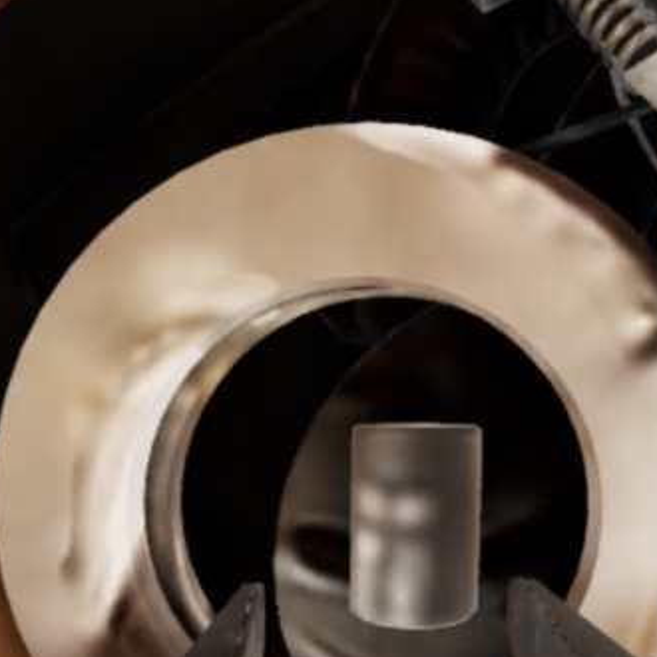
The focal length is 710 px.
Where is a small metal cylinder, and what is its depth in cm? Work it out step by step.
Location: (431, 548)
Edge pixels: (350, 526), (479, 526)
Size in the image = 479 - 350 = 129 px
True size ≈ 1.6 cm
Depth = focal length · true size / size in the image = 710 · 1.6 / 129 = 8.8 cm
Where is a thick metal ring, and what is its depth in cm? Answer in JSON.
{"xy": [182, 588], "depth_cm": 9.5}
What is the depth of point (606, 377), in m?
0.085
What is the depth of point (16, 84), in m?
0.114
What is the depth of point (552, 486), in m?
0.098
